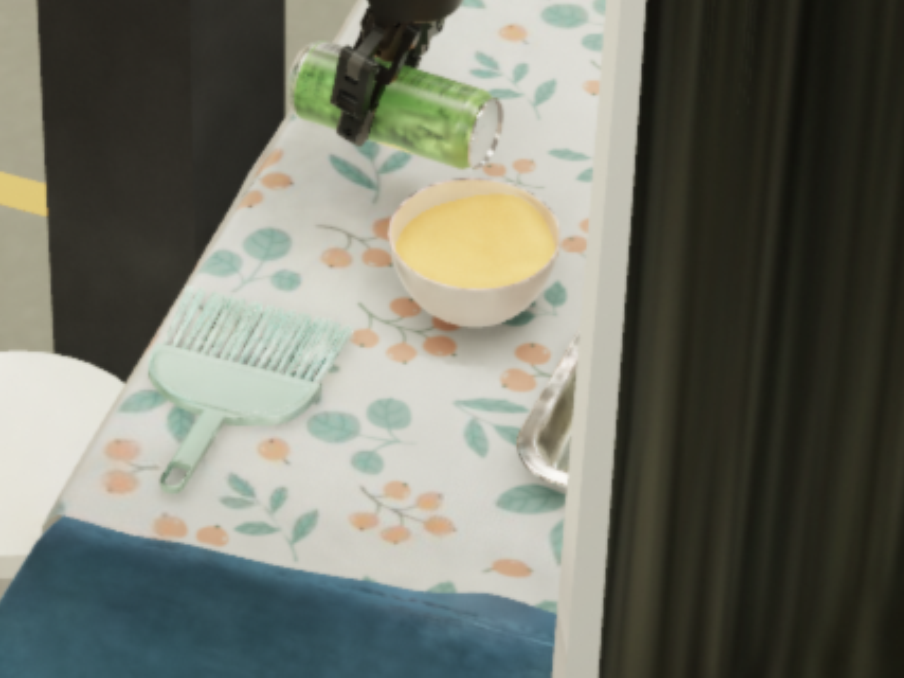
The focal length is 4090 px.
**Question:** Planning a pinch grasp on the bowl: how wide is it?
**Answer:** 0.11 m

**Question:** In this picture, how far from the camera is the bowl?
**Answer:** 2.76 m

